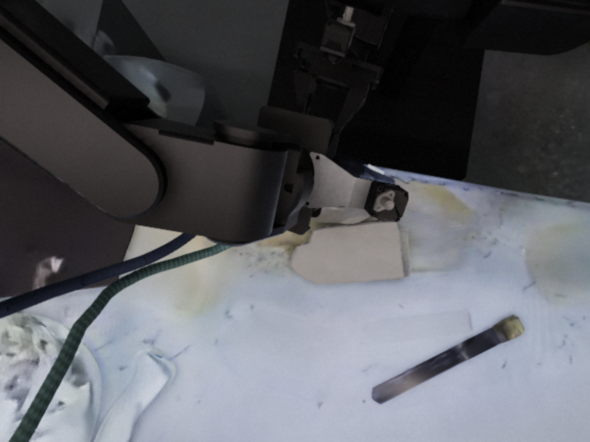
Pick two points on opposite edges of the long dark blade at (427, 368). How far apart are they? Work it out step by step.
Real span ≈ 22.3 cm
Edge pixels: (371, 397), (521, 322)
Span in the image = √((521 − 371)² + (397 − 322)²) = 168 px
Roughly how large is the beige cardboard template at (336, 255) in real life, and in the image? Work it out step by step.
Real span ≈ 14.8 cm
Edge pixels: (293, 260), (399, 249)
Span in the image = √((399 − 293)² + (260 − 249)²) = 107 px
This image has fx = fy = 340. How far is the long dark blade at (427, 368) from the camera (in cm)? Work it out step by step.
Depth = focal length × real span ÷ span in the image = 340 × 22.3 ÷ 168 = 45.1 cm
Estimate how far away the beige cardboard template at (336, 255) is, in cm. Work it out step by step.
Depth = focal length × real span ÷ span in the image = 340 × 14.8 ÷ 107 = 47.0 cm
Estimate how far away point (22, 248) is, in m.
0.49
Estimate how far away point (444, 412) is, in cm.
44.7
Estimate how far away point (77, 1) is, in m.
0.86
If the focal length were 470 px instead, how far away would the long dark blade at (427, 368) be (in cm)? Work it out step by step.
Depth = focal length × real span ÷ span in the image = 470 × 22.3 ÷ 168 = 62.4 cm
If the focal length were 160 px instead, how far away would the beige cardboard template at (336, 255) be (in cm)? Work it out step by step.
Depth = focal length × real span ÷ span in the image = 160 × 14.8 ÷ 107 = 22.1 cm
